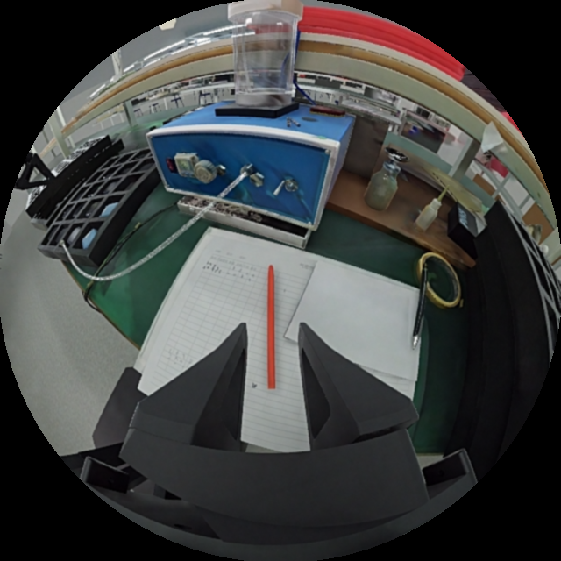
Work out how far the white record papers at pixel (150, 343) is from the white glue bottle at pixel (432, 209). Measure in m. 0.418
Work out how far the black tray at pixel (103, 243) is from the blue control box at pixel (217, 158). Measure in m. 0.222
Work out how far the surface at (171, 252) is from the surface at (169, 436). Measure in m. 0.251
